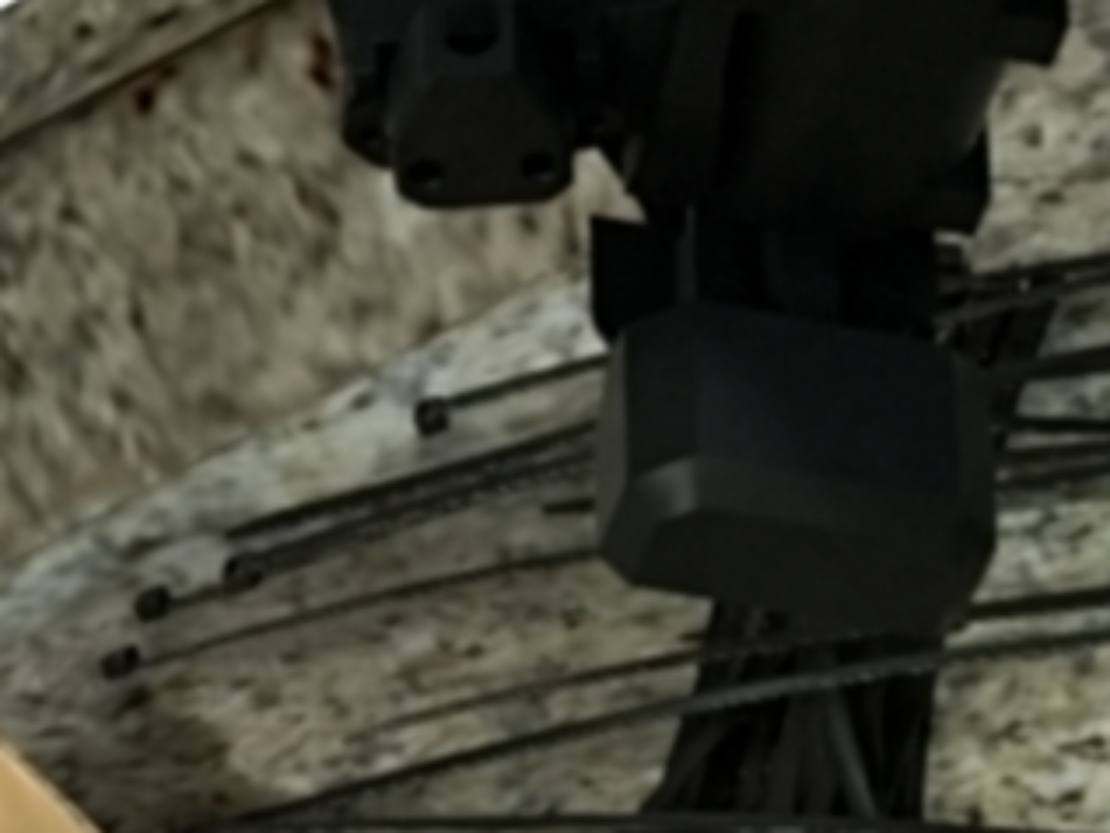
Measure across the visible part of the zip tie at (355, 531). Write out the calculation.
Actual span ≈ 7.0 cm
Edges: (220, 581), (578, 451)
Span in the image = √((578 - 220)² + (581 - 451)²) = 381 px
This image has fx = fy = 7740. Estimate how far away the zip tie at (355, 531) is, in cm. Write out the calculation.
Depth = focal length · actual span / span in the image = 7740 · 7.0 / 381 = 142.2 cm
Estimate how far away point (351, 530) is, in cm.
136.2
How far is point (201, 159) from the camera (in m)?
1.476
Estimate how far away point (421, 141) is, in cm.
122.5
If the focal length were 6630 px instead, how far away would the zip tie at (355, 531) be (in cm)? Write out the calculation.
Depth = focal length · actual span / span in the image = 6630 · 7.0 / 381 = 121.8 cm
